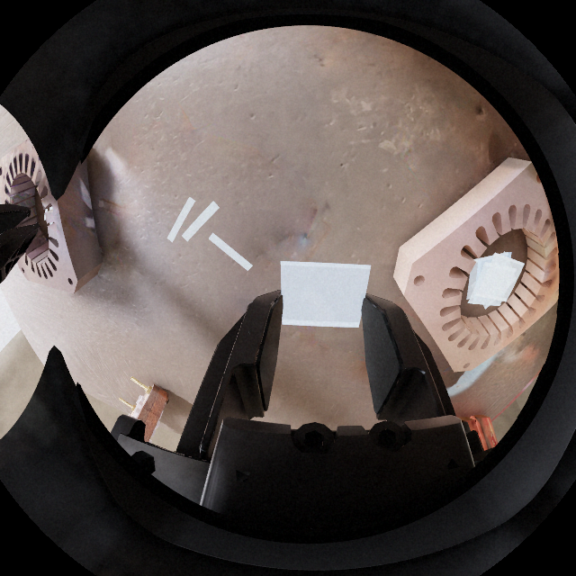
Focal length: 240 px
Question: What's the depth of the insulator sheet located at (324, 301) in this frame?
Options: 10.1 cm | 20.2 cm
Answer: 10.1 cm

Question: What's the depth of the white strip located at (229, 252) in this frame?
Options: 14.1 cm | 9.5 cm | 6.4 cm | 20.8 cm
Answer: 14.1 cm

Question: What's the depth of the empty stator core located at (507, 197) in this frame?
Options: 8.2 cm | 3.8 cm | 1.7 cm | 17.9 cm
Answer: 8.2 cm

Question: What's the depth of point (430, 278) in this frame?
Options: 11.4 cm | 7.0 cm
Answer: 11.4 cm

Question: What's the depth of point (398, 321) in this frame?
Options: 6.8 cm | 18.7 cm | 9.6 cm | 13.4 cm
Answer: 6.8 cm

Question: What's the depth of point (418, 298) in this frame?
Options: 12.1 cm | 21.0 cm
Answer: 12.1 cm

